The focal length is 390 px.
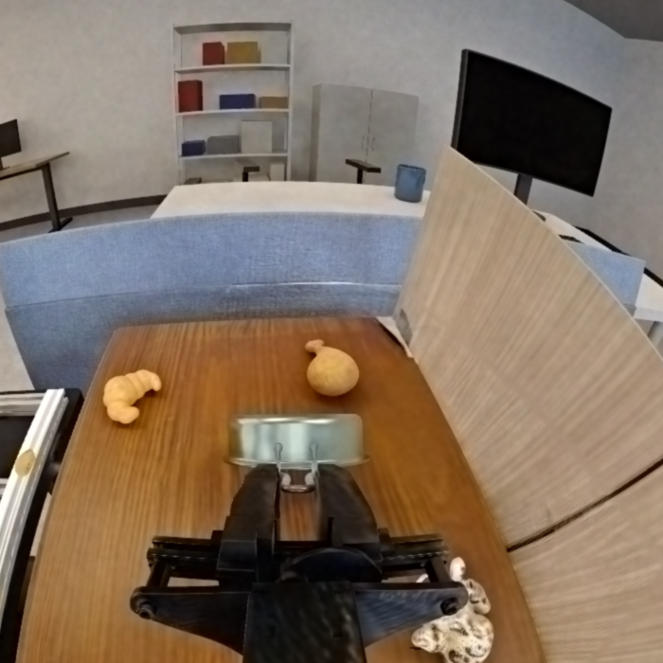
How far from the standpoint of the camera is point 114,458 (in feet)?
0.88

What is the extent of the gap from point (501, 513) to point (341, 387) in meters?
0.17

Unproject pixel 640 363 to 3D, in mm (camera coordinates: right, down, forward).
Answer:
(151, 9, 148)

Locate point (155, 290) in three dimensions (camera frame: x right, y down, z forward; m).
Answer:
(-0.226, -0.059, 0.470)

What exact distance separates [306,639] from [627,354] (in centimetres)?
18.8

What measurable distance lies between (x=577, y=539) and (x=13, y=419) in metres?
0.56

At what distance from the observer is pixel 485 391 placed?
289mm

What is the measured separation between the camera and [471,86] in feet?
3.06

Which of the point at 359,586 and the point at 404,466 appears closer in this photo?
the point at 359,586

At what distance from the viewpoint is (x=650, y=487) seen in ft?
0.43

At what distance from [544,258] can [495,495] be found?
0.17 m

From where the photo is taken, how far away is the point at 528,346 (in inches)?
9.41

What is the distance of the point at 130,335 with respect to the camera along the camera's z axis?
1.359 feet

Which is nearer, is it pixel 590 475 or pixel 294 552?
pixel 294 552

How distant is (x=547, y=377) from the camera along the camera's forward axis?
21.8 centimetres

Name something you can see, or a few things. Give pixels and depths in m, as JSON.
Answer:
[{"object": "brown toy chicken drumstick", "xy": [334, 380], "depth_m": 0.334}, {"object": "croissant", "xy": [137, 384], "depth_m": 0.318}, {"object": "spotted white toy", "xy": [458, 653], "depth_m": 0.150}, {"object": "silver metal pot", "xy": [310, 431], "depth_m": 0.212}, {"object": "blue mug", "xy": [414, 177], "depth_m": 0.973}]

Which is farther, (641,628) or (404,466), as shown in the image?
(404,466)

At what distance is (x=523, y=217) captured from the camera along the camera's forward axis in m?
0.24
